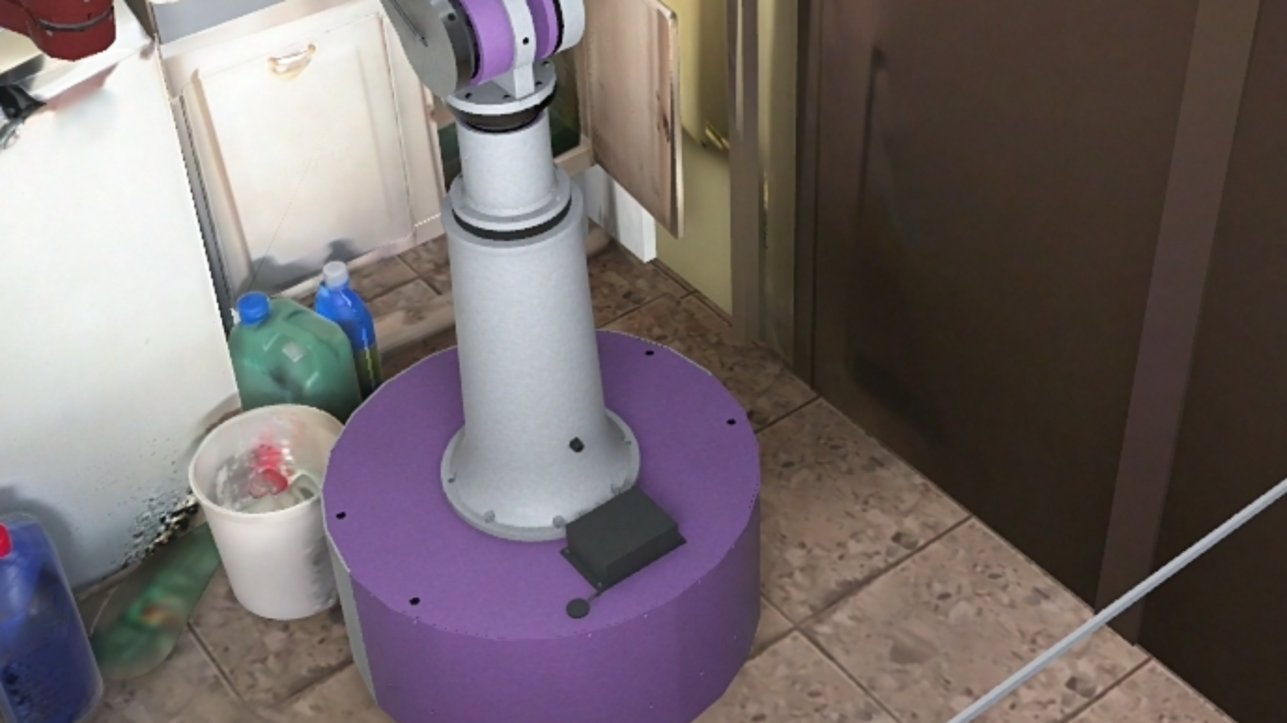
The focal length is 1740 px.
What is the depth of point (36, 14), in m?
1.650
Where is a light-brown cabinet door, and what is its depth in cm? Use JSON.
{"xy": [630, 122], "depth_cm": 271.2}
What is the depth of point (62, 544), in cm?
238.4
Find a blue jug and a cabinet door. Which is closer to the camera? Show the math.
Blue jug: at (34, 636), depth ≈ 218.0 cm
Cabinet door: at (322, 98), depth ≈ 251.6 cm
Depths: 218.0 < 251.6
Closer: blue jug
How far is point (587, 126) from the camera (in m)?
2.931
